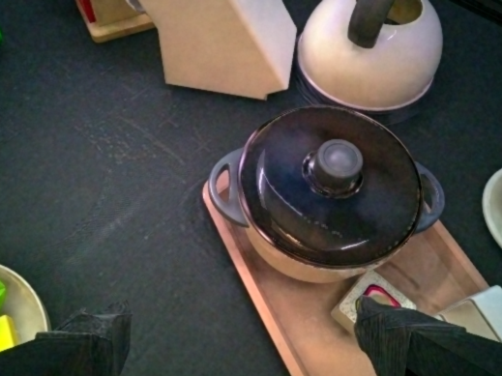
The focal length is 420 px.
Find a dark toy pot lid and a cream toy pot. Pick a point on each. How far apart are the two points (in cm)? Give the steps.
Dark toy pot lid: pixel (322, 208), depth ≈ 24.2 cm
Cream toy pot: pixel (231, 165), depth ≈ 27.7 cm
Offset in the image plane ≈ 5.9 cm
Depth offset = 27.7 - 24.2 = 3.5 cm
Straight-line distance = √(offset in the image plane² + depth offset²) = √(5.9² + 3.5²) = 6.9 cm
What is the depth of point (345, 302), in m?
0.266
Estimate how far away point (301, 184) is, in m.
0.249
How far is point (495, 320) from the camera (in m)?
0.248
